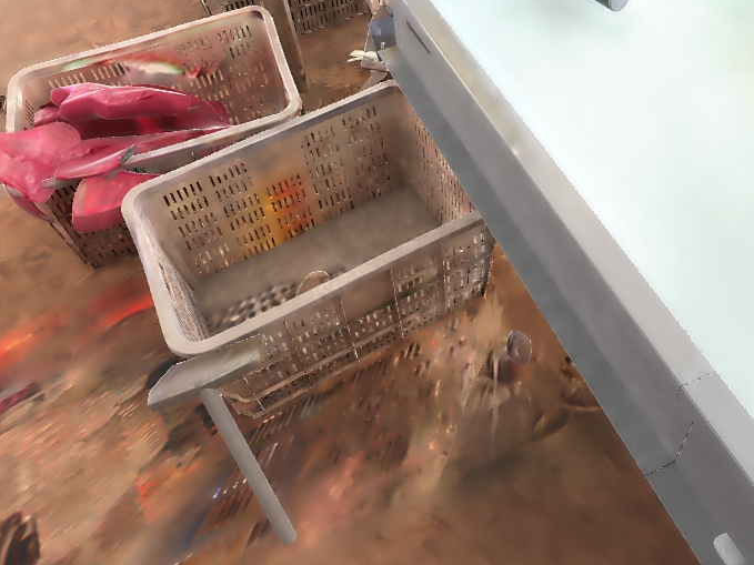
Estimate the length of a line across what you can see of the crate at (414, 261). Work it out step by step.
True size ≈ 43.0 cm
Edge pixels: (249, 137), (366, 358)
Size in the image = √((366 − 249)² + (358 − 137)²) = 250 px
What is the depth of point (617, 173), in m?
0.906
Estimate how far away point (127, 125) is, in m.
1.505
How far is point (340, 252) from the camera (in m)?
1.467
